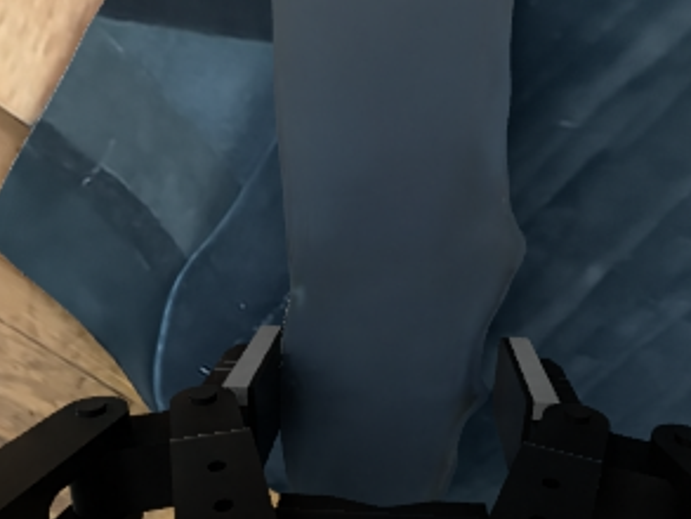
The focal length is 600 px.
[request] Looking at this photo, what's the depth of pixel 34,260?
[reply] 22.5 cm
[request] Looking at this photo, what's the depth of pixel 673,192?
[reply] 17.5 cm
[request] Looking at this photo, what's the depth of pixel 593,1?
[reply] 15.9 cm
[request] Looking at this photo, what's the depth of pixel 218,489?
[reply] 7.7 cm
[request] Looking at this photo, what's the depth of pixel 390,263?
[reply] 13.8 cm
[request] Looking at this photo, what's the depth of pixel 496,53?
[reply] 12.9 cm
